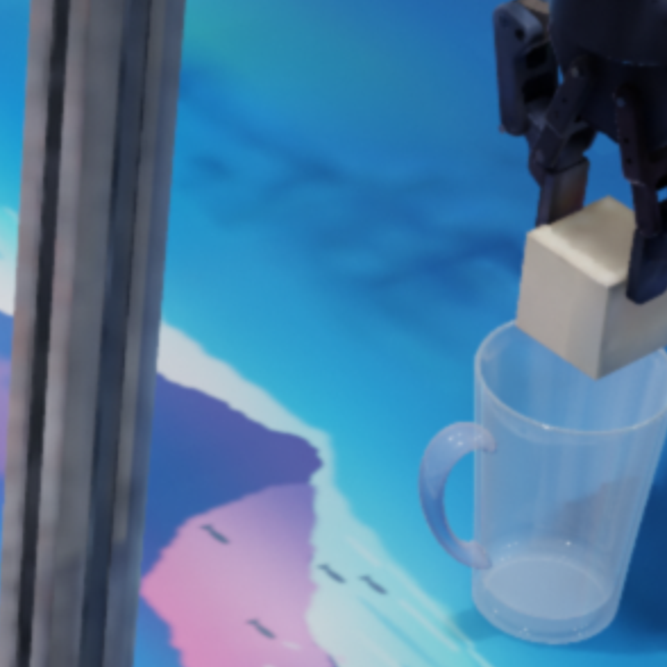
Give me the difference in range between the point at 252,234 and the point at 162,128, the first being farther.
It's 3.5 ft farther away.

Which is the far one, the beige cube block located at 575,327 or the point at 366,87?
the point at 366,87

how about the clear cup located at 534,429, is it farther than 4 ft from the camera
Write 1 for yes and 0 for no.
1

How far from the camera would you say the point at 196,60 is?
The point at 196,60 sits about 7.6 ft away.

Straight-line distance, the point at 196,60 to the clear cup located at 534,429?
The distance is about 1.7 ft.

